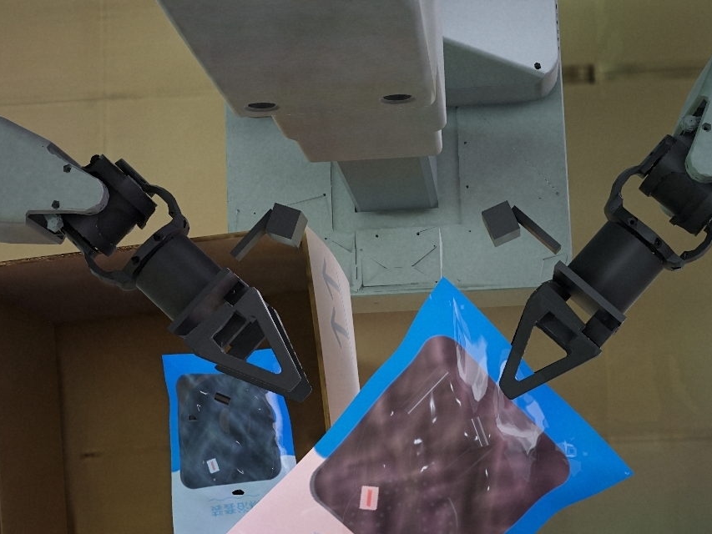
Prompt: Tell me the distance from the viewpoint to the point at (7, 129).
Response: 4.1 feet

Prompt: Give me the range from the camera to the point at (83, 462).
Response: 6.7 feet

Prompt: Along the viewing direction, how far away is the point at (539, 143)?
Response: 7.5 feet

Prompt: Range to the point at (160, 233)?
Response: 4.0 feet

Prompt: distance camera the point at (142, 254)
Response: 4.0 feet

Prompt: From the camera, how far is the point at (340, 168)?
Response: 6.6 feet

